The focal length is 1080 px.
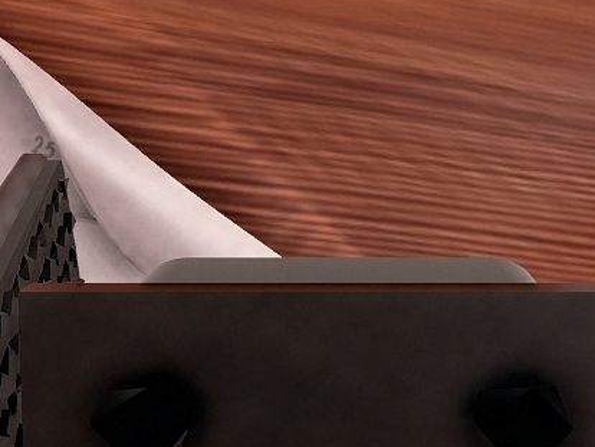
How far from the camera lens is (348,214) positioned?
316mm

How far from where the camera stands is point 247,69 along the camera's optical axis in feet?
1.01

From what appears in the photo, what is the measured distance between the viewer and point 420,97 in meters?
0.32

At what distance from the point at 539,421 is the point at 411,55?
0.28 metres

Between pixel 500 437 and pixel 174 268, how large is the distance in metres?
0.02

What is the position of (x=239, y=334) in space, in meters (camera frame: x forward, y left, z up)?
(0.047, 0.002, -0.005)

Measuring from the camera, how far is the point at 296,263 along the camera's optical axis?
0.06 m

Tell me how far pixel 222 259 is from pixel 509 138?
27.3 cm

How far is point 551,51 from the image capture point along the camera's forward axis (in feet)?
1.08

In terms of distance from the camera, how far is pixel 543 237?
329 millimetres

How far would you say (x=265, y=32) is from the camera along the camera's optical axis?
0.31 metres

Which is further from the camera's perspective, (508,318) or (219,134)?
(219,134)

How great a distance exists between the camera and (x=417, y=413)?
1.85 inches

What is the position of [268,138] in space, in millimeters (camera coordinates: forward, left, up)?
(310, 8, 24)

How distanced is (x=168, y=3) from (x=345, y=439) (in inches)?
10.58

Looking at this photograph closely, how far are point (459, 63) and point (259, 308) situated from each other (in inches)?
11.25

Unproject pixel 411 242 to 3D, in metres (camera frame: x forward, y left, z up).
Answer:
(0.320, -0.034, -0.006)

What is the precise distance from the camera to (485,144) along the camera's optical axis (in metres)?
0.33

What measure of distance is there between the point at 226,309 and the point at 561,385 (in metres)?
0.01

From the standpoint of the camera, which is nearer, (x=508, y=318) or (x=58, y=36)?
(x=508, y=318)
